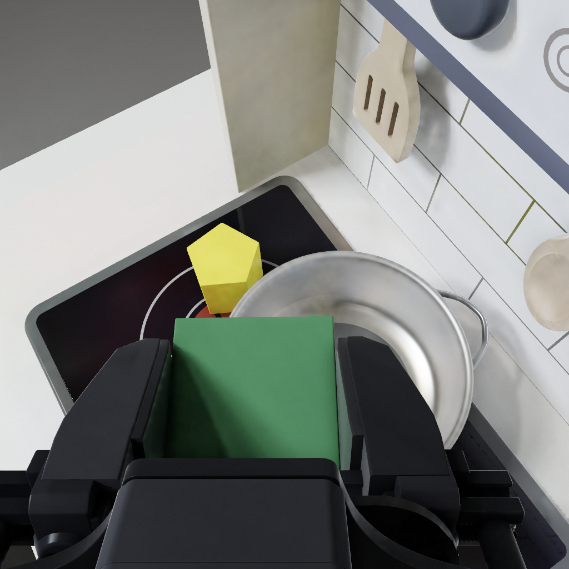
From where this photo was taken, how far away is the yellow block at (238, 262)?
A) 32 cm
B) 66 cm
C) 291 cm
D) 139 cm
=> A) 32 cm
In this picture, how far from the camera is the wooden slotted spatula at (382, 84)?
A) 16 cm
B) 44 cm
C) 26 cm
D) 72 cm
=> C) 26 cm
Judging from the image, how far is the yellow block at (238, 262) from the wooden slotted spatula at (382, 84)?
A) 17 cm
B) 35 cm
C) 24 cm
D) 12 cm
=> D) 12 cm
which of the spot at (432, 297) and the spot at (105, 86) does the camera see from farther away
A) the spot at (105, 86)
B) the spot at (432, 297)
=> A) the spot at (105, 86)
Camera-to-spot at (195, 465) range?
A) 14 cm
B) 7 cm
C) 2 cm
D) 4 cm
=> B) 7 cm
Is the spot at (250, 144) farther from the camera than the spot at (556, 376)?
A) No
B) Yes
=> B) Yes
So is the spot at (498, 313) further from the camera than 20 cm, would you say?
A) No
B) Yes
=> B) Yes
